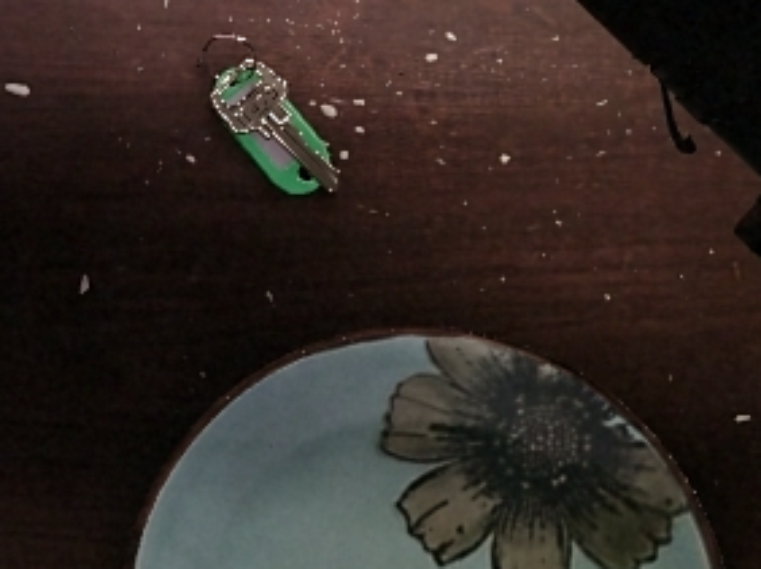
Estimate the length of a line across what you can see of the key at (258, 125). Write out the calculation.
Physical span ≈ 2.2 cm
Endpoints: (238, 142), (289, 102)
Span in the image = √((289 − 238)² + (142 − 102)²) = 65 px
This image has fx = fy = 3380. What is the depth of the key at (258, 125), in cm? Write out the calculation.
Depth = focal length × physical span ÷ span in the image = 3380 × 2.2 ÷ 65 = 114.4 cm
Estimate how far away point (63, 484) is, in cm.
110.2
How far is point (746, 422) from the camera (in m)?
1.126
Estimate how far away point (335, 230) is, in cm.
112.3
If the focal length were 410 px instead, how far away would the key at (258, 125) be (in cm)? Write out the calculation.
Depth = focal length × physical span ÷ span in the image = 410 × 2.2 ÷ 65 = 13.9 cm
